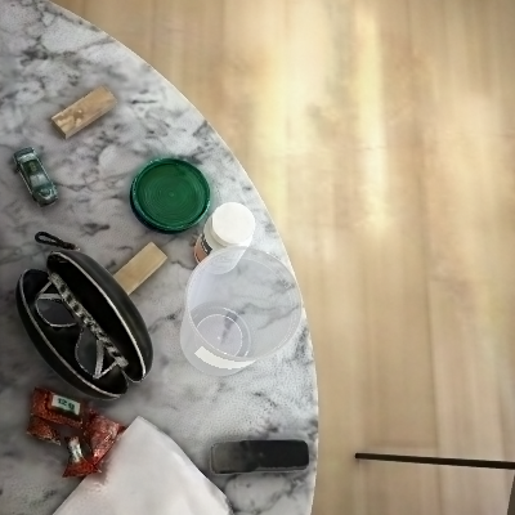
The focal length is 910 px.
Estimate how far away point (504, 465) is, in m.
1.42
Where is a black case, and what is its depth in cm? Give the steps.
Position in the image: (135, 341)
Edge pixels: (35, 347), (119, 284)
Size in the image = √((119 − 35)² + (347 − 284)²) = 105 px
True size ≈ 10.3 cm
Depth = focal length × true size / size in the image = 910 × 10.3 / 105 = 89.3 cm
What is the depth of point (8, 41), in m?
1.06
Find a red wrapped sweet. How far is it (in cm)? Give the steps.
Position in the image: (74, 447)
Edge pixels: (77, 436), (81, 474)
Size in the image = √((81 − 77)² + (474 − 436)²) = 38 px
True size ≈ 3.9 cm
Depth = focal length × true size / size in the image = 910 × 3.9 / 38 = 93.4 cm
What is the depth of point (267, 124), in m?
1.98
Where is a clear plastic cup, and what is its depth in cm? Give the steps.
Position in the image: (223, 312)
Edge pixels: (241, 246), (241, 369)
Size in the image = 369 − 246 = 123 px
True size ≈ 12.9 cm
Depth = focal length × true size / size in the image = 910 × 12.9 / 123 = 95.4 cm
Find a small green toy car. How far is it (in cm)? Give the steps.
Position in the image: (34, 180)
Edge pixels: (21, 149), (50, 205)
Size in the image = √((50 − 21)² + (205 − 149)²) = 63 px
True size ≈ 7.2 cm
Depth = focal length × true size / size in the image = 910 × 7.2 / 63 = 104.0 cm
